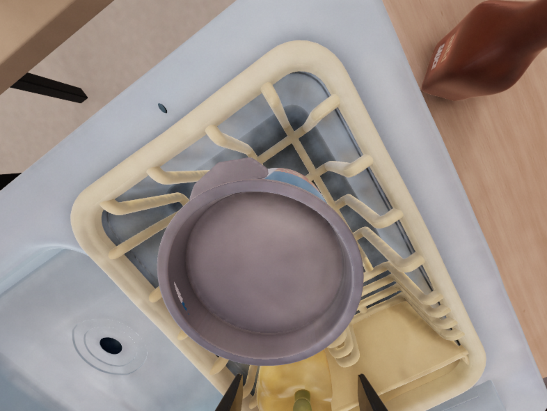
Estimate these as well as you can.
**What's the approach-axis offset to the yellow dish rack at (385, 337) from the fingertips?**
Around 2.6 cm to go.

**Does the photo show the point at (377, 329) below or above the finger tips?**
In the photo, the point at (377, 329) is above the finger tips.

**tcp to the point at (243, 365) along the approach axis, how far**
I'd say 2.2 cm.

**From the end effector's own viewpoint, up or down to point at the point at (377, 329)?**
The gripper should go up.

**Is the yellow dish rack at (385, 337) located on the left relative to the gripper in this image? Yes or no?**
no

